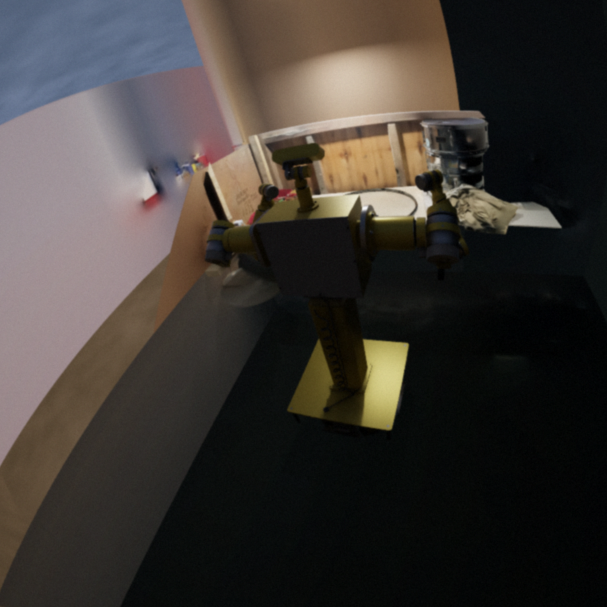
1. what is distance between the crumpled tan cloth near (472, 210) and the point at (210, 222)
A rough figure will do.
Roughly 1.5 meters
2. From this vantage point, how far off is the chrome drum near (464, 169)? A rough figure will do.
Roughly 1.4 meters
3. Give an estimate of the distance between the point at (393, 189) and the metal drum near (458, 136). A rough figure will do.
Roughly 0.6 meters
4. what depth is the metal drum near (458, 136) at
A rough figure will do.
Roughly 1.3 meters
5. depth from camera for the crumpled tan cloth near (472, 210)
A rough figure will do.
Roughly 1.4 meters
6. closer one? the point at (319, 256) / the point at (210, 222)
The point at (319, 256)
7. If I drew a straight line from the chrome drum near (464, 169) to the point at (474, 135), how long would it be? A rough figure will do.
Roughly 0.2 meters
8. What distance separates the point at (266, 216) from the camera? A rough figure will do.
Roughly 0.9 meters
